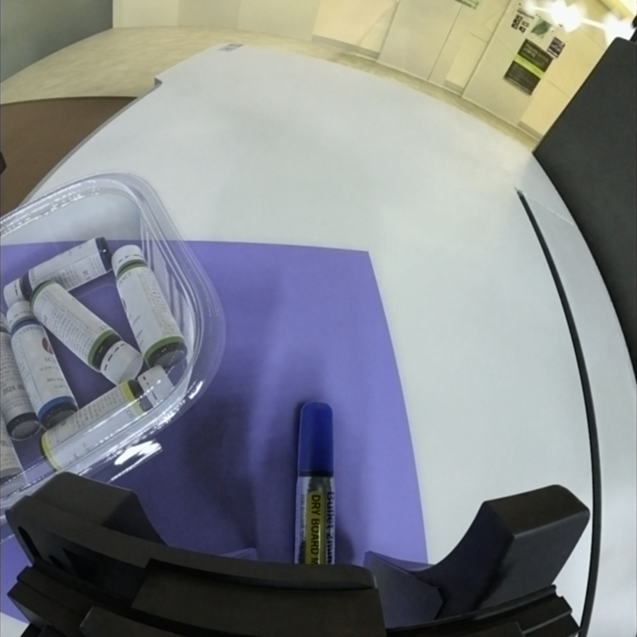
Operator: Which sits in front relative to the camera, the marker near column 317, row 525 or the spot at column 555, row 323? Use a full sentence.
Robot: Comparing how far the marker near column 317, row 525 and the spot at column 555, row 323 are from the camera, the nearer is the marker near column 317, row 525.
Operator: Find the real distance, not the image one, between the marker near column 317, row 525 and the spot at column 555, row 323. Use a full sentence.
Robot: The actual distance between the marker near column 317, row 525 and the spot at column 555, row 323 is close to 304 millimetres.
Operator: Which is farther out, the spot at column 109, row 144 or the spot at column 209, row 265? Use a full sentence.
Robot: Between the spot at column 209, row 265 and the spot at column 109, row 144, the one that lies farther from the camera is the spot at column 109, row 144.
